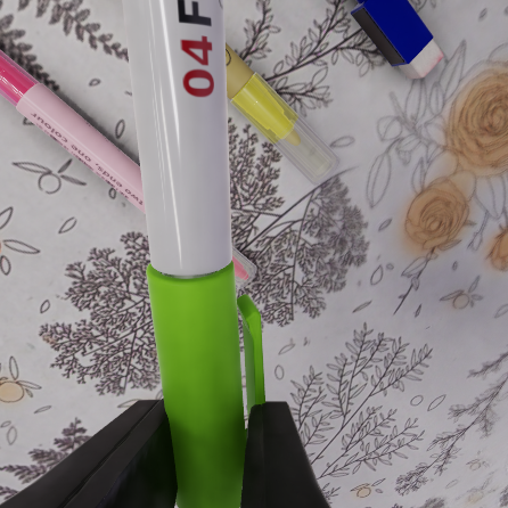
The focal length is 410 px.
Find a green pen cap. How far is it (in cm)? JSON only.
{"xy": [204, 426], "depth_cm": 5.7}
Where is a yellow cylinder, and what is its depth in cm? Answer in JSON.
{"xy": [319, 164], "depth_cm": 13.6}
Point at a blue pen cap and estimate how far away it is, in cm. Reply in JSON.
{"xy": [385, 21], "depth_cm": 12.3}
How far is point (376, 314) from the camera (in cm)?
17.9
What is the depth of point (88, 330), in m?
0.16
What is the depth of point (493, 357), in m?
0.20
